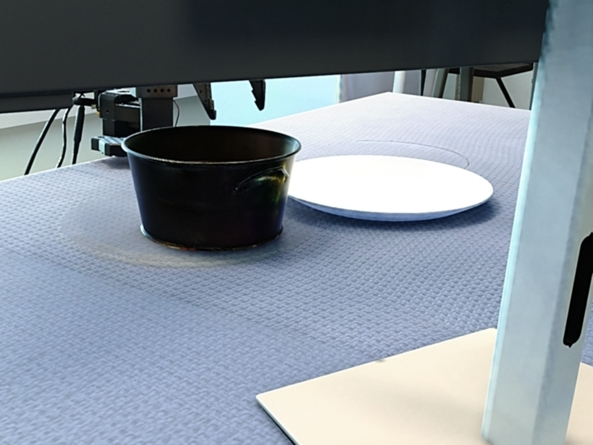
- z offset the white plate near x=318, y=190 from the black pot near x=207, y=188: 0.234 m
- z offset the point at x=307, y=277 from the point at x=226, y=324: 0.096 m
- z offset the point at x=400, y=214 from the point at x=371, y=315: 0.198 m
- distance from the black pot near x=207, y=188 to the point at x=226, y=324: 0.165 m
- the point at x=280, y=223 depth from viewpoint: 0.837 m
- depth of the point at x=233, y=158: 0.909 m
- distance camera to the point at x=301, y=127: 1.359 m
